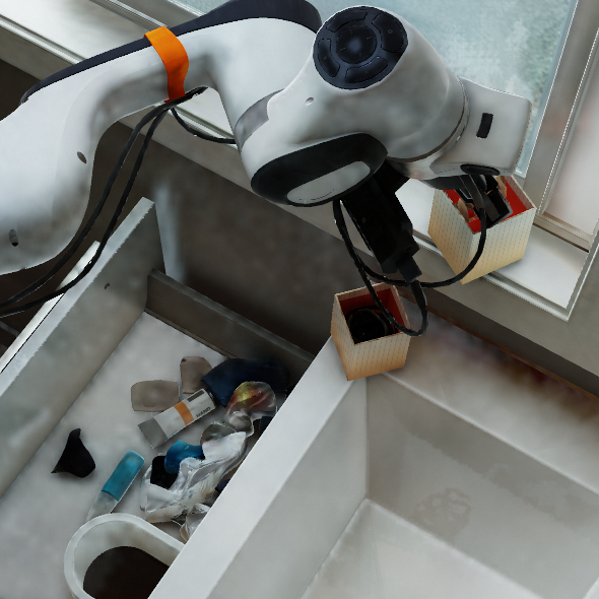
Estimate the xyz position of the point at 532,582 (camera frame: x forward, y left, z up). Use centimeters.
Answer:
(143.6, -25.2, -30.6)

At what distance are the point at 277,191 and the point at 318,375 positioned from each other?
42.0 centimetres

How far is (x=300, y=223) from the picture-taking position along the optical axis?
1489mm

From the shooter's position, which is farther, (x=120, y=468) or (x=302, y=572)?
(x=120, y=468)

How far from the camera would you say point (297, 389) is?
142.2 centimetres

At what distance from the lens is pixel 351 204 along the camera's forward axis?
115.4 cm

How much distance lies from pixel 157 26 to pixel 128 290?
14.10 inches

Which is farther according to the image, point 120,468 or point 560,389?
point 120,468

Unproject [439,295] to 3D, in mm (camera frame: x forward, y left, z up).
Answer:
(1442, -151, 4)

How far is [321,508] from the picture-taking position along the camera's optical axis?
4.695 feet

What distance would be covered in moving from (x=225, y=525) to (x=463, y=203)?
0.402 m

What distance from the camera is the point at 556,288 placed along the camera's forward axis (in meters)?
1.342

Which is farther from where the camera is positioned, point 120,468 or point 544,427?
point 120,468

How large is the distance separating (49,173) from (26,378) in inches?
23.16

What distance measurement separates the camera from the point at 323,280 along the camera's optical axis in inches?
61.52

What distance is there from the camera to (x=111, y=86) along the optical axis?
105.1 centimetres

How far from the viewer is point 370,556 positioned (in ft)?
4.793

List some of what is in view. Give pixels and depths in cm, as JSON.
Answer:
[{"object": "flat beige rounded rectangle", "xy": [164, 391], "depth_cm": 170.1}]
